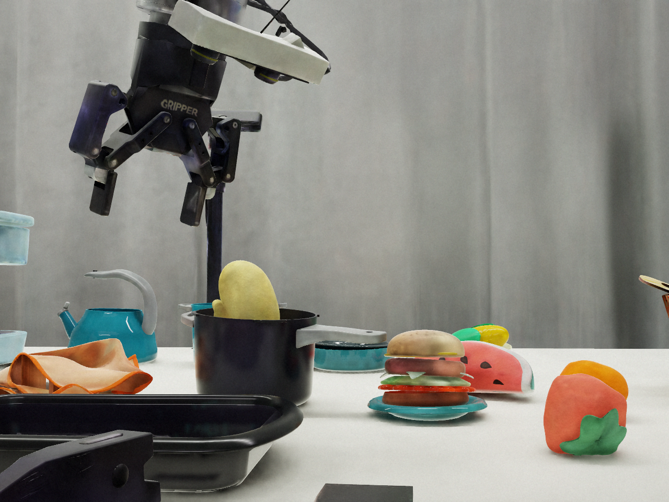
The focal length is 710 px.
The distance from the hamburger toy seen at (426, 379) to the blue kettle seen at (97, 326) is 56.1 cm.
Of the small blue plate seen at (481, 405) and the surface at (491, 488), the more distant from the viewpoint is the small blue plate seen at (481, 405).
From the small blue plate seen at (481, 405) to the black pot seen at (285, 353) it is 17.1 cm.
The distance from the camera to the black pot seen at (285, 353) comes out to 62.0 cm.
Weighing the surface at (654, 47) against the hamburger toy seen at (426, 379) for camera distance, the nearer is the hamburger toy seen at (426, 379).
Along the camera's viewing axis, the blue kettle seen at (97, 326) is 97.0 cm out.
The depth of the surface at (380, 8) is 131.9 cm.
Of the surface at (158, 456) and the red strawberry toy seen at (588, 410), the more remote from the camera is the red strawberry toy seen at (588, 410).
